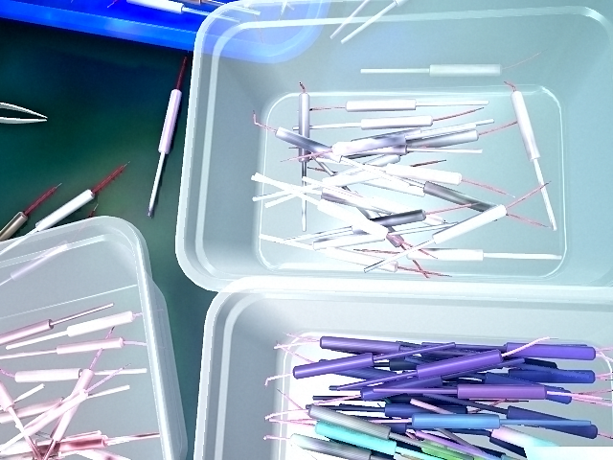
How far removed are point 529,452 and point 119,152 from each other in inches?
10.24

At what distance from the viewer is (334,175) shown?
1.141 ft

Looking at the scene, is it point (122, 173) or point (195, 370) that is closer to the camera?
point (195, 370)

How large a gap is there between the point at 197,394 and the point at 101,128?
0.16 meters

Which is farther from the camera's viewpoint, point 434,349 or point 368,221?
point 368,221

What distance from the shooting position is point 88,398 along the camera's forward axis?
35.1 centimetres

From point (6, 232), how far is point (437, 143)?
23.9 centimetres

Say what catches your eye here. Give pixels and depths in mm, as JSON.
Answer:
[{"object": "cylindrical component", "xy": [43, 224], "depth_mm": 379}, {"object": "cylindrical components", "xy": [395, 180], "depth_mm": 338}]

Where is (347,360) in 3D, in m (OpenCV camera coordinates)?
(0.018, 0.058, 0.304)

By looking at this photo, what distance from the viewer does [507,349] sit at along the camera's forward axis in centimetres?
29.8

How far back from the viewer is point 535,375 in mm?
305

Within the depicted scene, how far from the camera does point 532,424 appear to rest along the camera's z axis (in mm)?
287

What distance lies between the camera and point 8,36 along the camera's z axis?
0.42 metres

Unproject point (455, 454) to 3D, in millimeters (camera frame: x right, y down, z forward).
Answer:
(63, 94, 290)

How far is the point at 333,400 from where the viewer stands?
310mm

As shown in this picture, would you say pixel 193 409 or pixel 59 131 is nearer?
pixel 193 409

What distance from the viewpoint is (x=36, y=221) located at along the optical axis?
38.7 centimetres

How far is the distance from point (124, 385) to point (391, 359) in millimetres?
137
